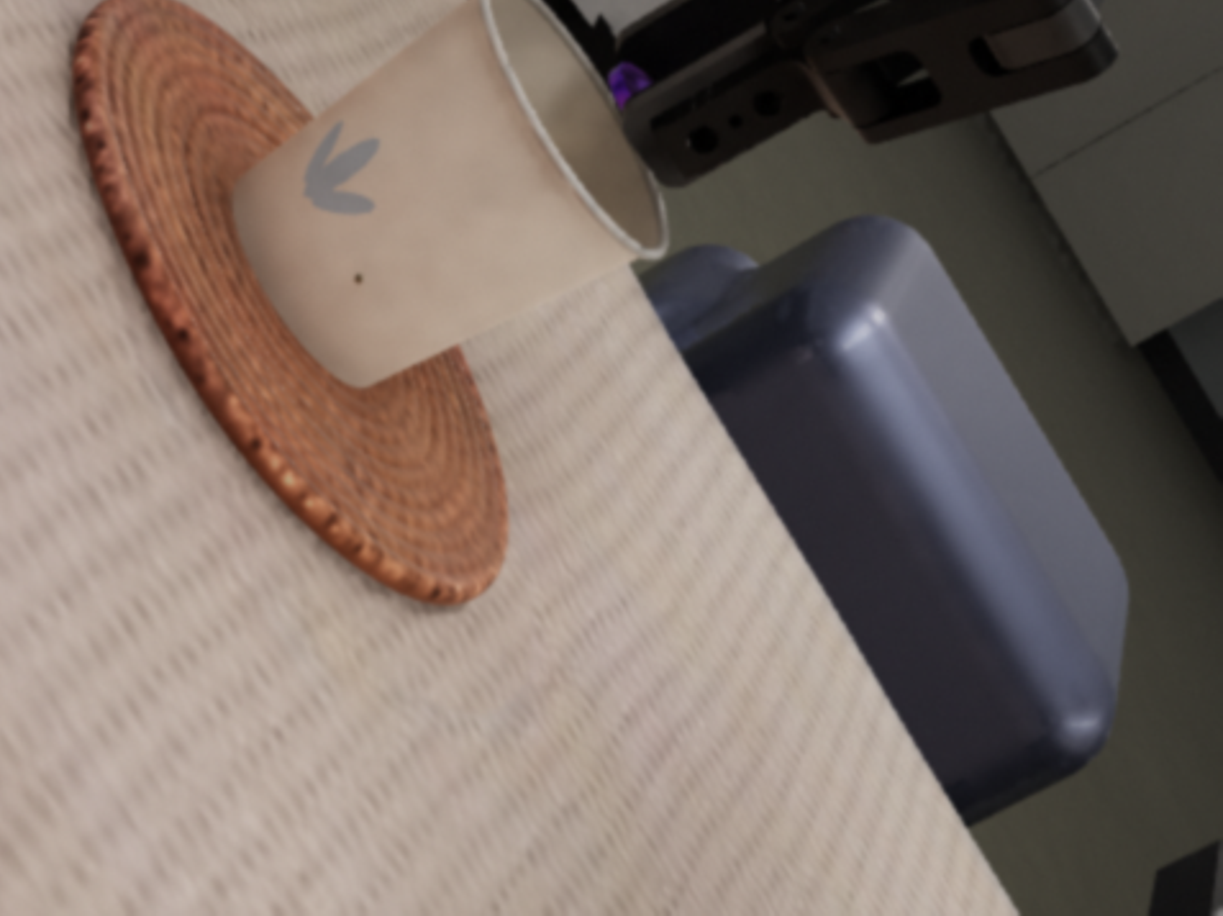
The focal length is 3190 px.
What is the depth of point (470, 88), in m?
0.67
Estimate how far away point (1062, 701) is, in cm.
115.9
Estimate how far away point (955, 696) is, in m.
1.16
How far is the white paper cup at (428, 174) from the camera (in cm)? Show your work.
Physical size ≈ 6.1 cm
Edges: (374, 70), (503, 320)
Size in pixels = √((503 - 374)² + (320 - 70)²) = 281 px
Distance from the camera = focal length · physical size / size in pixels = 3190 · 6.1 / 281 = 69.2 cm
